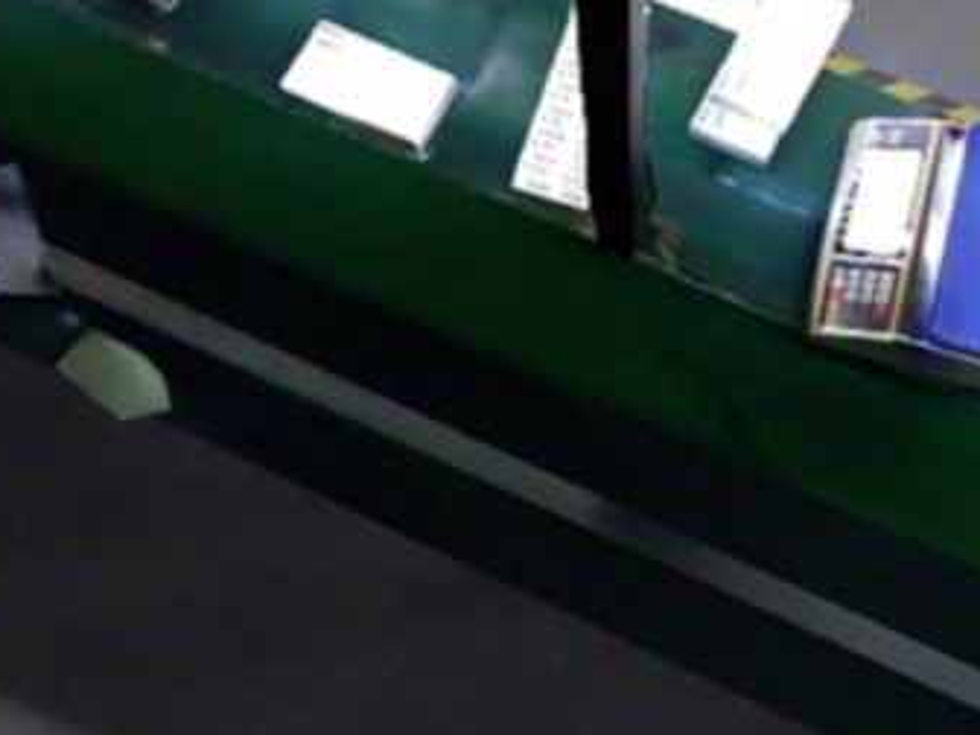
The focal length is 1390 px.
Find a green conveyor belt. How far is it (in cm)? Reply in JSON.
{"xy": [762, 368], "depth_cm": 165.7}
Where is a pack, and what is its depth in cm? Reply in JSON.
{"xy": [762, 51], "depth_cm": 173.9}
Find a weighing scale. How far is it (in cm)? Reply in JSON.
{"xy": [867, 261], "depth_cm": 163.7}
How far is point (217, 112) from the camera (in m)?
1.787
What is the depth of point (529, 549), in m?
1.583
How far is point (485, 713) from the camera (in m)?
2.226
